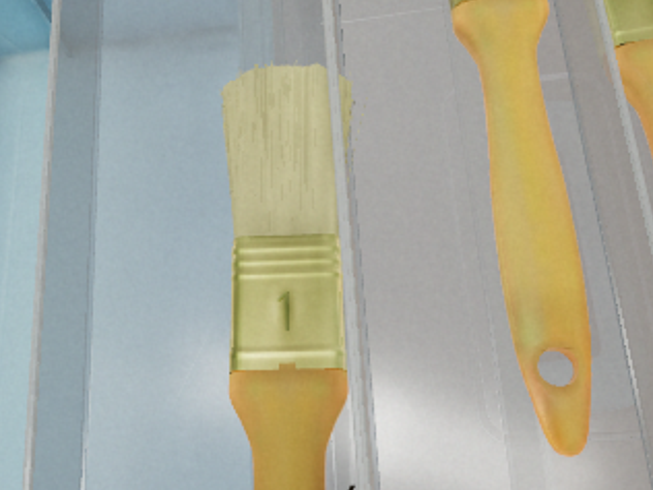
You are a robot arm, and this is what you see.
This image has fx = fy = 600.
Input: Distance of the yellow paintbrush at (277, 147) from the lens?
Output: Around 4.9 inches.
Input: I'm trying to tell which is farther from the camera, the spot at pixel (496, 240) or the spot at pixel (304, 433).
Output: The spot at pixel (496, 240) lies farther out.
Input: Please tell me the depth of the spot at pixel (540, 226) as seen from the camera.
Output: The spot at pixel (540, 226) sits about 5.1 inches away.
Input: Guess how far the spot at pixel (331, 280) is from the lens.
Output: Depth: 4.4 inches.
Input: The spot at pixel (645, 83) — depth?
Output: About 5.4 inches.
Input: closer to camera: the spot at pixel (7, 321) or the spot at pixel (323, 251)?
Output: The spot at pixel (323, 251).
